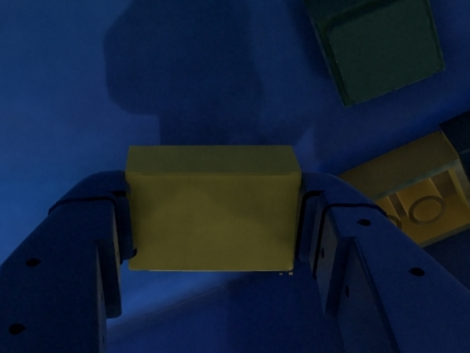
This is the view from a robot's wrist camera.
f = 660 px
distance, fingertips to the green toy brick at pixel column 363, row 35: 3.2 cm
